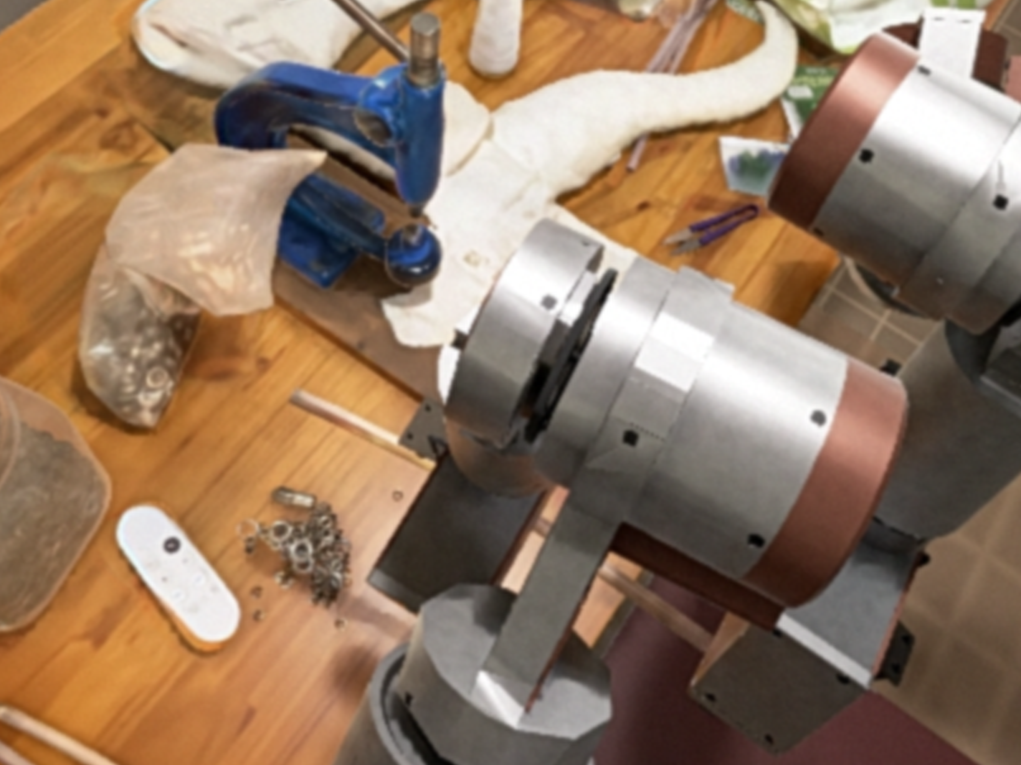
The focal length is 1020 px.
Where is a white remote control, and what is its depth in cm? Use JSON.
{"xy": [145, 535], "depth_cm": 74.2}
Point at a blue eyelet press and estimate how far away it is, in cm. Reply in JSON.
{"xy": [376, 246], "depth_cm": 82.9}
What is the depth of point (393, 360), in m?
0.83
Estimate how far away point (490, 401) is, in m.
0.26
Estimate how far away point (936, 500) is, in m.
0.36
